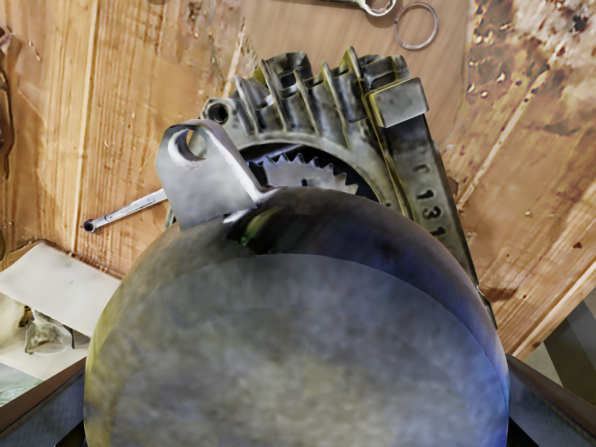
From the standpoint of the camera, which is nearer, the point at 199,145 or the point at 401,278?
the point at 401,278

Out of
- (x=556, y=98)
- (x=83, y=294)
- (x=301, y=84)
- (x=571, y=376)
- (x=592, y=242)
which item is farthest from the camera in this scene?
(x=571, y=376)

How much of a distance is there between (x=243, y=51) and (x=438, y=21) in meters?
0.12

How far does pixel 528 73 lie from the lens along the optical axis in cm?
23.4

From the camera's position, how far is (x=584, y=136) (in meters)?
0.24

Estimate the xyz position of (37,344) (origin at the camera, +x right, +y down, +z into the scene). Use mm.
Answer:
(-230, 107, 366)

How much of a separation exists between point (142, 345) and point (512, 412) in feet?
0.24

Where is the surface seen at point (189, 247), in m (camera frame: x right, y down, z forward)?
(-0.019, 0.004, 0.072)

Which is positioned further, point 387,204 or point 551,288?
point 551,288

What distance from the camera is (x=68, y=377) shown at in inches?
3.25

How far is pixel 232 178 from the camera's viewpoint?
75 mm

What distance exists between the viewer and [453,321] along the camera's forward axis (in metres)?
0.07

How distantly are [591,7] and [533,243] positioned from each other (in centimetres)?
14.0

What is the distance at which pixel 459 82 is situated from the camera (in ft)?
0.80

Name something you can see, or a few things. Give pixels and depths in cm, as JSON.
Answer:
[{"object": "small combination wrench", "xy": [130, 207], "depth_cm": 32.8}, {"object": "thin washer", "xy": [428, 41], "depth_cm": 23.5}]

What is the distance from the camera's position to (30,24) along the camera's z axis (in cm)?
28.2

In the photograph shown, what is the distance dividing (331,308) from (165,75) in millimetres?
260

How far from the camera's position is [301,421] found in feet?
0.23
